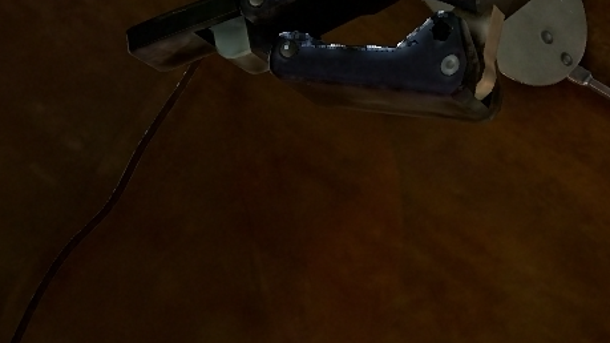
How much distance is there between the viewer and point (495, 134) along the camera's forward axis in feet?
1.987

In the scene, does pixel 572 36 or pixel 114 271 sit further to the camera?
pixel 572 36

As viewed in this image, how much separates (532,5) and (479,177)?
2.75 inches

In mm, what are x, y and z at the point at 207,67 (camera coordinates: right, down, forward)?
(-37, -39, 608)

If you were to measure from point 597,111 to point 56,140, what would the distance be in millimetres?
203

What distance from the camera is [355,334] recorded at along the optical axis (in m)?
0.573

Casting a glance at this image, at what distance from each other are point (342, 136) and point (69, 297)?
0.384 ft

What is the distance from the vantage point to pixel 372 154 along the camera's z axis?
0.599 metres

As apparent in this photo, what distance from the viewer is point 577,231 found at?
593mm

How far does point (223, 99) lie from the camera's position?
0.603 metres

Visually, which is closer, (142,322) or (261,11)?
(261,11)

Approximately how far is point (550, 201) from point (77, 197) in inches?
6.82

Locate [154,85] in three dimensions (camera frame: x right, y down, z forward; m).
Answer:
(-0.056, -0.032, 0.603)

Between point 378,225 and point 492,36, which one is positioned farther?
point 378,225

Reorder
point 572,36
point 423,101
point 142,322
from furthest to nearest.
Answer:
point 572,36
point 142,322
point 423,101

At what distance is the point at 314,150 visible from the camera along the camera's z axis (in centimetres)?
59.8

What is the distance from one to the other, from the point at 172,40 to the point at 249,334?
0.147 m

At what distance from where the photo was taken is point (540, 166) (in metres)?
0.602

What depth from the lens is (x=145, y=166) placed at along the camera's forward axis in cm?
59.1

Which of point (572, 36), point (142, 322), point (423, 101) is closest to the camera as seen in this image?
point (423, 101)

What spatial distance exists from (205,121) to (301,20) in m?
0.160

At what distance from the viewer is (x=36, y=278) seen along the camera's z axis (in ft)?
1.876

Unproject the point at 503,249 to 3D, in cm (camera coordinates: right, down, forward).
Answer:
(7.2, 2.8, 58.9)
